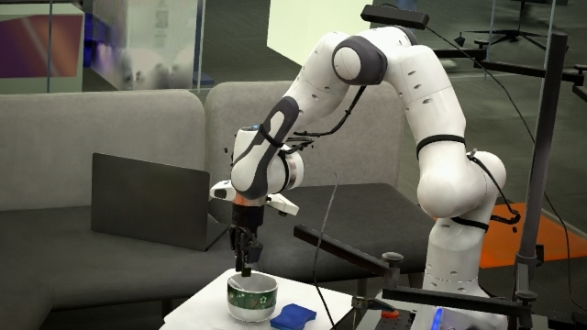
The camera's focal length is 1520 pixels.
Prompt: What distance is the laptop near column 116, row 188 from the camera at?
Response: Maybe 15ft.

Prompt: Give the depth of the blue sponge near column 293, row 318 relative to the camera.
Response: About 12ft.

Prompt: Say the depth of the point at column 177, row 181.
Response: It's roughly 14ft from the lens.

